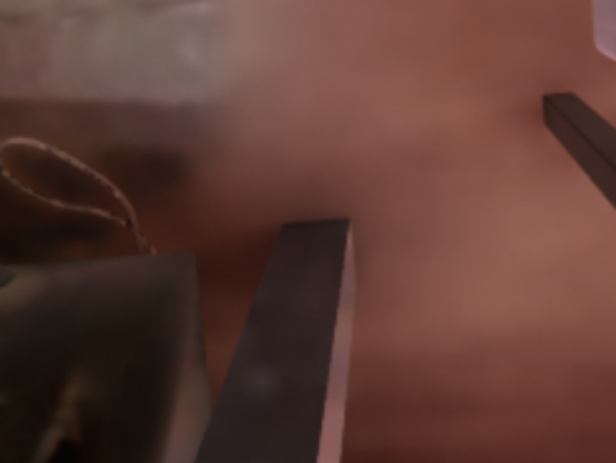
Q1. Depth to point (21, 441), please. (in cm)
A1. 64 centimetres

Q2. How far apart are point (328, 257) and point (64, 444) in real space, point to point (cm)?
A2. 30 centimetres

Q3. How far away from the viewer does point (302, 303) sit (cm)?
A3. 77 centimetres

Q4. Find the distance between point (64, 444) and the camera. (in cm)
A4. 63 centimetres

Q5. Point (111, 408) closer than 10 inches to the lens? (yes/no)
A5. No

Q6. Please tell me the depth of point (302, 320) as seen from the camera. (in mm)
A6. 737 millimetres

